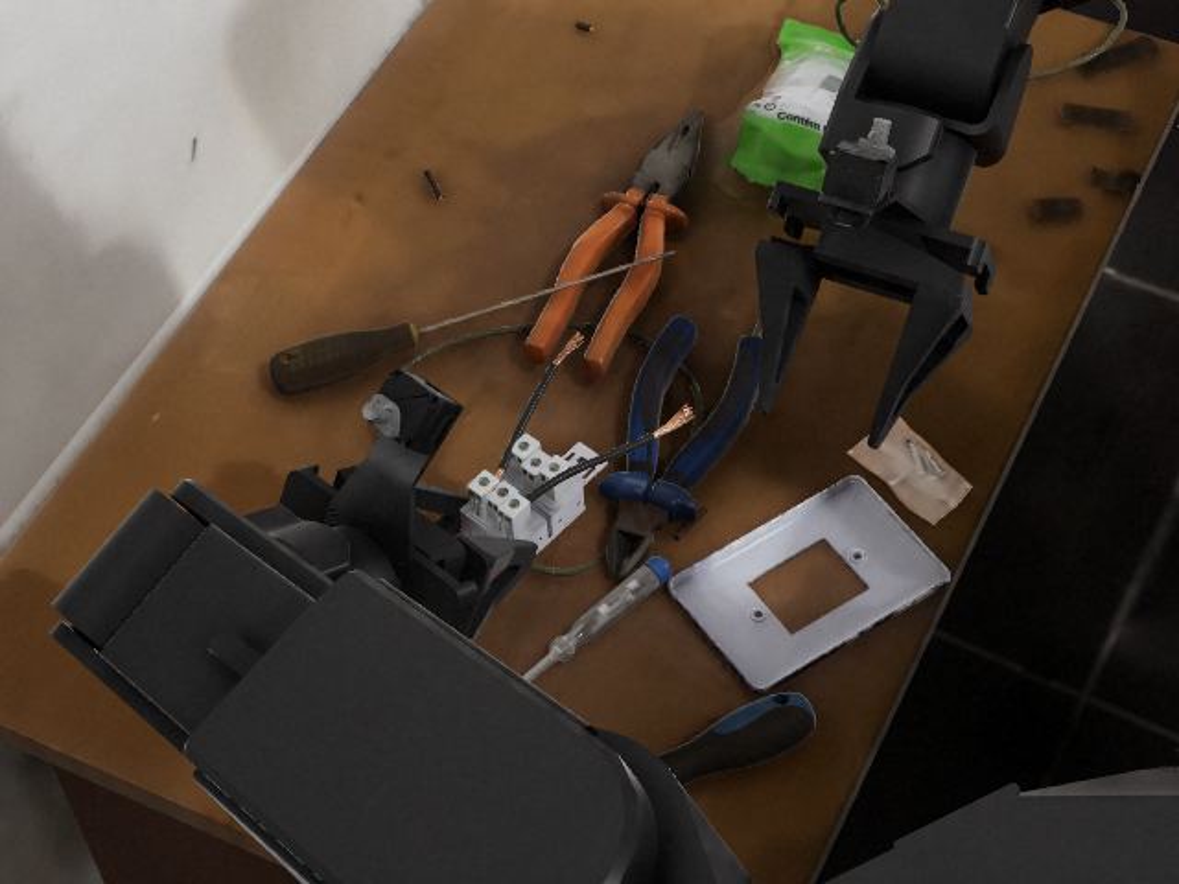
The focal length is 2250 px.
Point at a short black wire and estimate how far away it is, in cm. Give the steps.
Pixel: (686, 415)
Opposite edges: (526, 499), (692, 410)
Size in the image = sqrt((692 - 526)**2 + (499 - 410)**2) = 188 px
Real size ~ 8.7 cm
Distance from the camera = focal length * real size / size in the image = 2250 * 8.7 / 188 = 104.1 cm
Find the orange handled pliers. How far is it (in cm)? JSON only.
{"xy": [643, 205], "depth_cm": 123.9}
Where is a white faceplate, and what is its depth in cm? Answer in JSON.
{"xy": [774, 658], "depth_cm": 108.0}
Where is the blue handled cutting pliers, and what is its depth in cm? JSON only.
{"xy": [623, 557], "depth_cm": 111.0}
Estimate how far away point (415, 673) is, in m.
0.675
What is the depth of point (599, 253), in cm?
122.5
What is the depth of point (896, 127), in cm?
102.4
